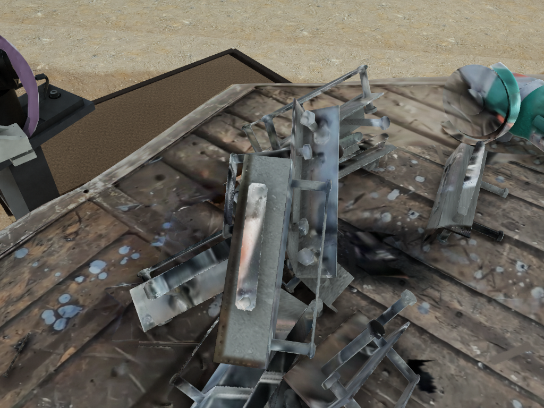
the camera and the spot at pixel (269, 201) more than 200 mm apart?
Yes
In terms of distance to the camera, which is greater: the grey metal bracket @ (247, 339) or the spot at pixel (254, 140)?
The spot at pixel (254, 140)
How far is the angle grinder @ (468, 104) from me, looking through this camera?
644 mm
